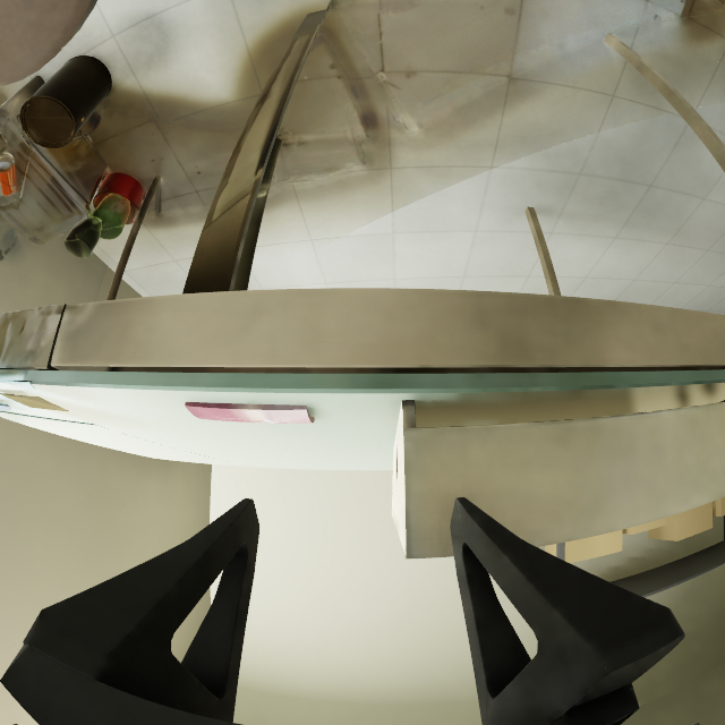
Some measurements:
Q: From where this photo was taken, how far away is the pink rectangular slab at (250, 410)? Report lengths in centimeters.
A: 16.9 centimeters
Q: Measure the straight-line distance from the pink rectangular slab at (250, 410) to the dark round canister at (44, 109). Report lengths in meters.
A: 0.897 meters
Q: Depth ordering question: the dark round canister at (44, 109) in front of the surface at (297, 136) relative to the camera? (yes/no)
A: yes
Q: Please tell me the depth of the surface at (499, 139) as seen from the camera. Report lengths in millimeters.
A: 814 millimeters
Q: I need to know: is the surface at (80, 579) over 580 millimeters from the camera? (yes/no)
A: yes
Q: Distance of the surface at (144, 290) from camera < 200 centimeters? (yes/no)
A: yes
